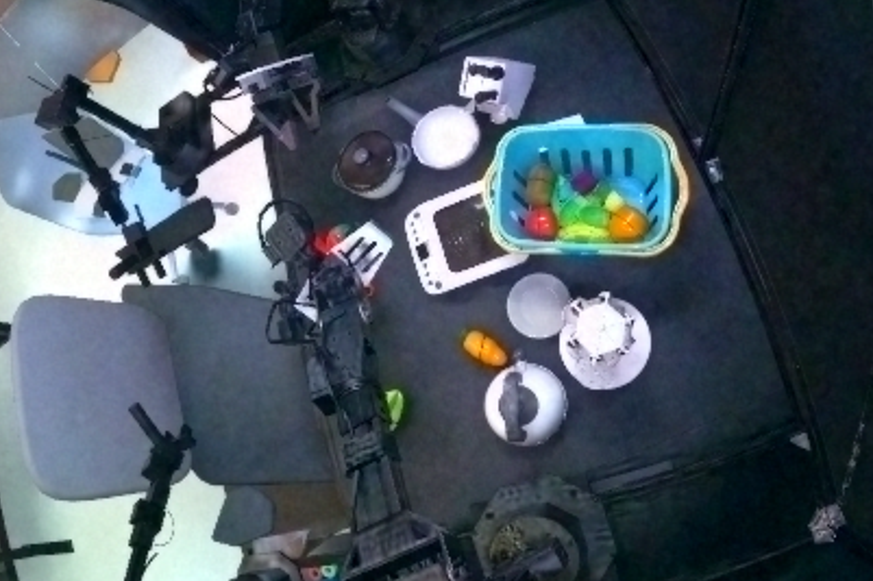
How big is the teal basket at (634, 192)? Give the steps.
Physical span ≈ 28.7 cm
Endpoints: (483, 190), (687, 190)
Span in pixels = 687 − 483 = 204 px
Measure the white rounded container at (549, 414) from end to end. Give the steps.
Physical span ≈ 11.8 cm
Endpoints: (500, 437), (550, 372)
Span in pixels = √((550 − 500)² + (437 − 372)²) = 82 px
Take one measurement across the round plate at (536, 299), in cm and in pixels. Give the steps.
Physical span ≈ 10.0 cm
Endpoints: (538, 274), (538, 339)
Span in pixels = 339 − 274 = 65 px
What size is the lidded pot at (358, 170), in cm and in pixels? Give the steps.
Physical span ≈ 11.5 cm
Endpoints: (344, 185), (391, 138)
Span in pixels = √((391 − 344)² + (185 − 138)²) = 66 px
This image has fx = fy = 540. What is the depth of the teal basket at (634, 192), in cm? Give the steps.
Depth = focal length × physical span ÷ span in pixels = 540 × 28.7 ÷ 204 = 76.0 cm
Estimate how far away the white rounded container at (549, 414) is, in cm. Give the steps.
Depth = focal length × physical span ÷ span in pixels = 540 × 11.8 ÷ 82 = 77.7 cm
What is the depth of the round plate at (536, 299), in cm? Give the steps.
Depth = focal length × physical span ÷ span in pixels = 540 × 10.0 ÷ 65 = 83.1 cm
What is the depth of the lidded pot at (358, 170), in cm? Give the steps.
Depth = focal length × physical span ÷ span in pixels = 540 × 11.5 ÷ 66 = 94.1 cm
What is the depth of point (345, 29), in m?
0.90
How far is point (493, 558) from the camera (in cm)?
67.5
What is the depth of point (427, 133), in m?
0.92
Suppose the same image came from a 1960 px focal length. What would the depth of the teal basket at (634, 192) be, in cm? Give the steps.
Depth = focal length × physical span ÷ span in pixels = 1960 × 28.7 ÷ 204 = 275.7 cm
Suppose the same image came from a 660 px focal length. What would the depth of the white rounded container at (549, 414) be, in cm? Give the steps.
Depth = focal length × physical span ÷ span in pixels = 660 × 11.8 ÷ 82 = 95.0 cm
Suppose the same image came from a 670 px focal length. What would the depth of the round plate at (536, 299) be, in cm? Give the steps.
Depth = focal length × physical span ÷ span in pixels = 670 × 10.0 ÷ 65 = 103.1 cm
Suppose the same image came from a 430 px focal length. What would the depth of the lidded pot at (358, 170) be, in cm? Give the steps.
Depth = focal length × physical span ÷ span in pixels = 430 × 11.5 ÷ 66 = 74.9 cm
